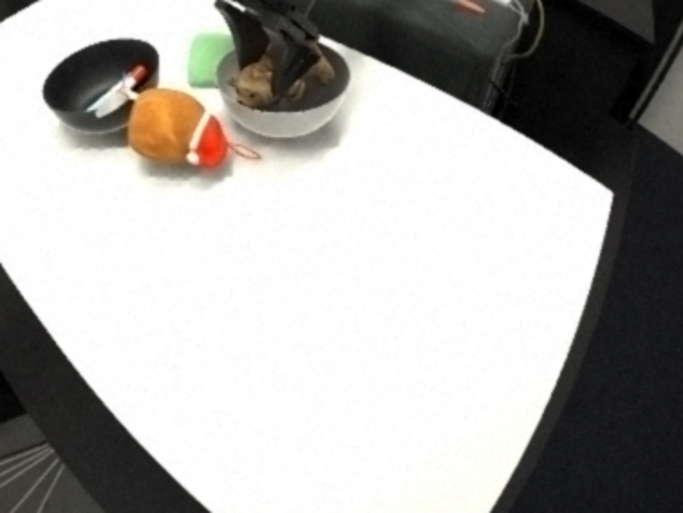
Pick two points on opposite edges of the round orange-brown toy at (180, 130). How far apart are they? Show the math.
Physical size ≈ 16.3 cm
Opposite edges: (130, 114), (261, 156)
Size in pixels = √((261 - 130)² + (156 - 114)²) = 138 px
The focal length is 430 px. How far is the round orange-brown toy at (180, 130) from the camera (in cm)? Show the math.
Distance from the camera = focal length × physical size / size in pixels = 430 × 16.3 / 138 = 50.8 cm
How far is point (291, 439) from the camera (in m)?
0.330
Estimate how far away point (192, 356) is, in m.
0.377
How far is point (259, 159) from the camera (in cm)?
52.7
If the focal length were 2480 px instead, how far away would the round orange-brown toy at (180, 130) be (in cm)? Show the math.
Distance from the camera = focal length × physical size / size in pixels = 2480 × 16.3 / 138 = 292.9 cm
